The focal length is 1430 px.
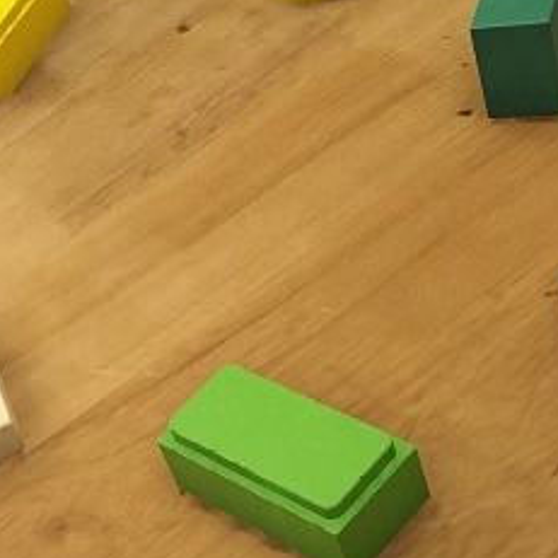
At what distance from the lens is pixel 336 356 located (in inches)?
16.29

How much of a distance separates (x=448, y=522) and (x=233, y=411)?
6.1cm

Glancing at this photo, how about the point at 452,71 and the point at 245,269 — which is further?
the point at 452,71

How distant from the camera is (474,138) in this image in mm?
472

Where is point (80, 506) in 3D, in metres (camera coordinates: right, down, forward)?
(-0.055, 0.064, 0.396)

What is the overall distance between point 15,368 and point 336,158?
129mm

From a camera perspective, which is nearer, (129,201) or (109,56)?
(129,201)

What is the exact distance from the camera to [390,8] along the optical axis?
545 mm

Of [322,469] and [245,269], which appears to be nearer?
[322,469]

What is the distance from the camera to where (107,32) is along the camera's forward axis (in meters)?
0.592

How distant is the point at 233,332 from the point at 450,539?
0.107 metres

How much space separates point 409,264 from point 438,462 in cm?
8.0

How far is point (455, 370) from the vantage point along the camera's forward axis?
397 millimetres

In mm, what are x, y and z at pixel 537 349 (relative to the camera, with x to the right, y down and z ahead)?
(70, 19, 395)

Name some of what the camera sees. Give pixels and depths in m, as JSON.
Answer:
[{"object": "green block", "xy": [539, 80], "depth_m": 0.460}, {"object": "yellow block", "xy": [1, 18], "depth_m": 0.574}, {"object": "green toy brick", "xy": [344, 498], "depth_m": 0.342}]

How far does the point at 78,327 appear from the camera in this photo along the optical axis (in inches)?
17.90

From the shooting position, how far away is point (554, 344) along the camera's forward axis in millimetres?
395

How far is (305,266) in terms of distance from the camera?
1.466ft
